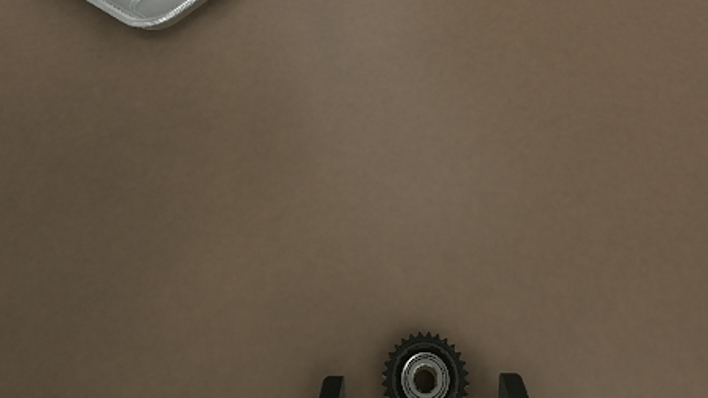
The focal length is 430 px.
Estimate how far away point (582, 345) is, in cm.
15.6
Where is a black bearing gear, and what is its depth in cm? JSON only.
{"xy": [413, 350], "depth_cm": 14.6}
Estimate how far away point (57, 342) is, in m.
0.158
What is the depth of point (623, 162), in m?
0.198
